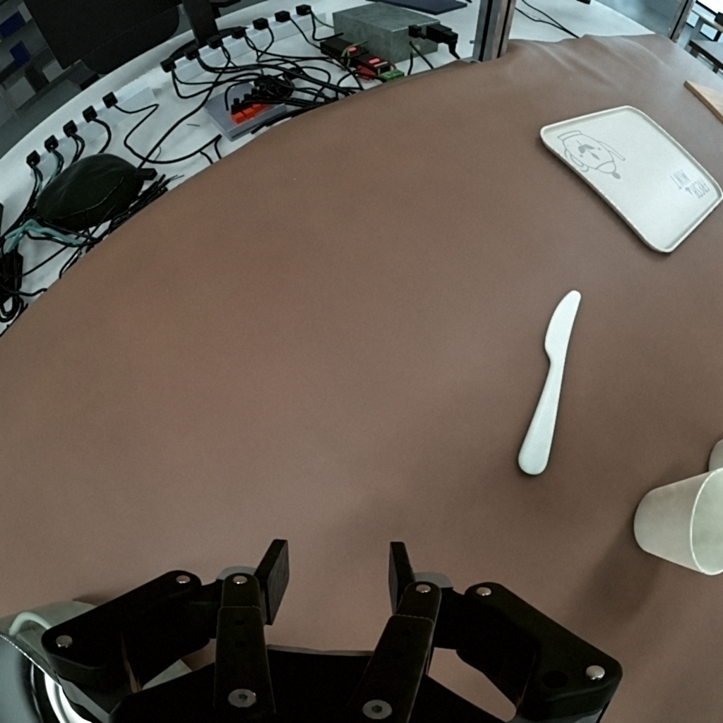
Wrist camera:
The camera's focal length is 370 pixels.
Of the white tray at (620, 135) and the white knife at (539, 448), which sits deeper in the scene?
white tray
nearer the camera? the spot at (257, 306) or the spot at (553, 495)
spot at (553, 495)
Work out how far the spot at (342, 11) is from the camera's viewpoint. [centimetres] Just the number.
45.1
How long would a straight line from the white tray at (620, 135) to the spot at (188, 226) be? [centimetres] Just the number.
59.8
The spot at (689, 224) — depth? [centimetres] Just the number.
32.6
